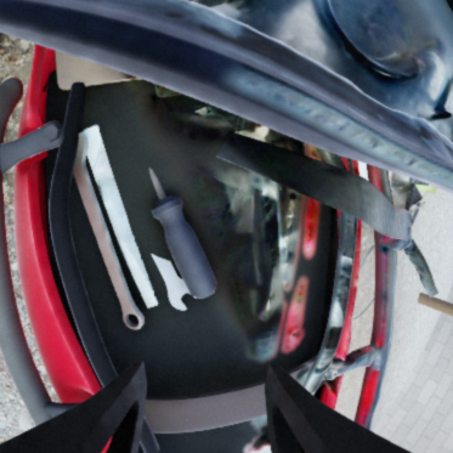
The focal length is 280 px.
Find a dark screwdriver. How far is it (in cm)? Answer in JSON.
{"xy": [194, 266], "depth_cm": 18.1}
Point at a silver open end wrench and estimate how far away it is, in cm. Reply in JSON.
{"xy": [174, 284], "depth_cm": 19.8}
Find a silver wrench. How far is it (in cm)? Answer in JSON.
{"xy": [90, 192], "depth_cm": 17.3}
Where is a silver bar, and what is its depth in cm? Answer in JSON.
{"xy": [98, 170], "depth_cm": 17.5}
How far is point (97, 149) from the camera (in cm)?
17.2
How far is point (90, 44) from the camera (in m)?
0.077
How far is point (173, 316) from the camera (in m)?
0.204
